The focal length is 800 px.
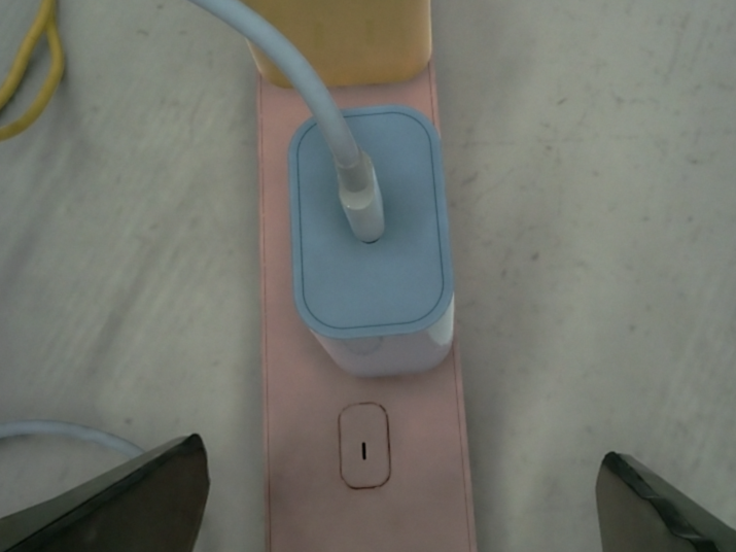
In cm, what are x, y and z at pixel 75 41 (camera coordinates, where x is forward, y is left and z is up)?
(23.9, 8.5, 6.8)

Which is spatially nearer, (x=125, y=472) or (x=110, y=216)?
(x=125, y=472)

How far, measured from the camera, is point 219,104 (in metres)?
0.229

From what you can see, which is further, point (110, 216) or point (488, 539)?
point (110, 216)

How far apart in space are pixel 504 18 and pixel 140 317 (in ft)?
0.430

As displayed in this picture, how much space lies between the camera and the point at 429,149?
0.472ft

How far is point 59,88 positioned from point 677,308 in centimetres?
18.1

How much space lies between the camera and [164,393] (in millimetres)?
207

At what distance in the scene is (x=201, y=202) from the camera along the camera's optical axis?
22.1 centimetres

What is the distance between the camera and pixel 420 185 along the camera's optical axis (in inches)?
5.59

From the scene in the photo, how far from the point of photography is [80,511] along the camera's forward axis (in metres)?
0.104

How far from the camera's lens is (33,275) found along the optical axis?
0.721 ft

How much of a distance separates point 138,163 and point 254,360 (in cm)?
6.6

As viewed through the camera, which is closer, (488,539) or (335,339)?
(335,339)

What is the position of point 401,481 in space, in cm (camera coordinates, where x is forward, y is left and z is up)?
(16.9, -0.7, -4.3)

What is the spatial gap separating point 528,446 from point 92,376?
112mm

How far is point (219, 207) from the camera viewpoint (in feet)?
0.723
